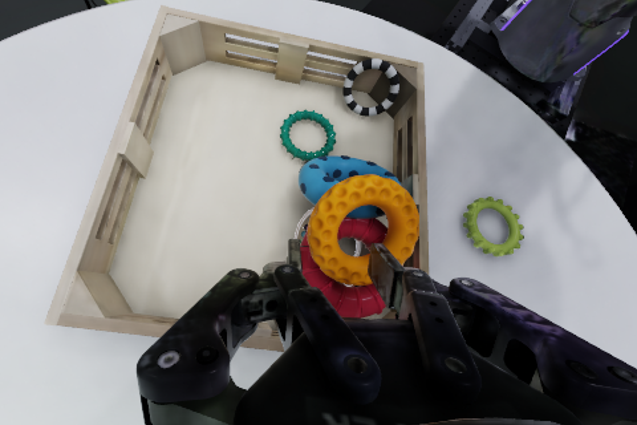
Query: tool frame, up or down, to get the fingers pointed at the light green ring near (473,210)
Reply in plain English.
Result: In the gripper's frame, pointing straight at the light green ring near (473,210) requires the gripper to move down.
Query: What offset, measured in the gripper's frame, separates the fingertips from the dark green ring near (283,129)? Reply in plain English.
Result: 33 mm left, 74 mm up and 157 mm forward, gripper frame.
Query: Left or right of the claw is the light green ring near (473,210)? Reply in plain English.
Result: For the light green ring near (473,210), it's right.
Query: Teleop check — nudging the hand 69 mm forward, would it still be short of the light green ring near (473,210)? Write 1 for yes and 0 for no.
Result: 1
